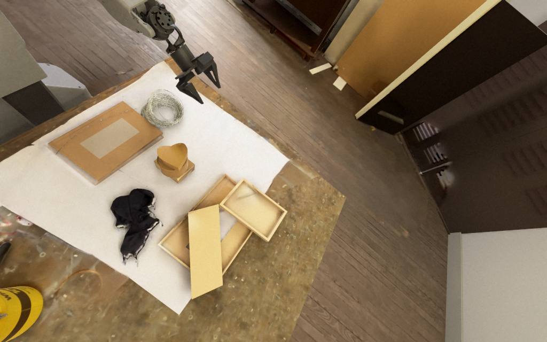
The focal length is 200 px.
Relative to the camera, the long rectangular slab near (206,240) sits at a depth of 577 mm.
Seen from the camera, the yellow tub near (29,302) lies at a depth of 408 mm.
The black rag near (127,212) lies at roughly 553 mm from the camera.
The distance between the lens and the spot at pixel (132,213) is 552 mm.
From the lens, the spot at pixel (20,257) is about 460 mm away.
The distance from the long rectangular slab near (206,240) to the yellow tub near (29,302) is 361 mm.
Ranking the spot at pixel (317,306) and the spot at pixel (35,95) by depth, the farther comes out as the spot at pixel (317,306).
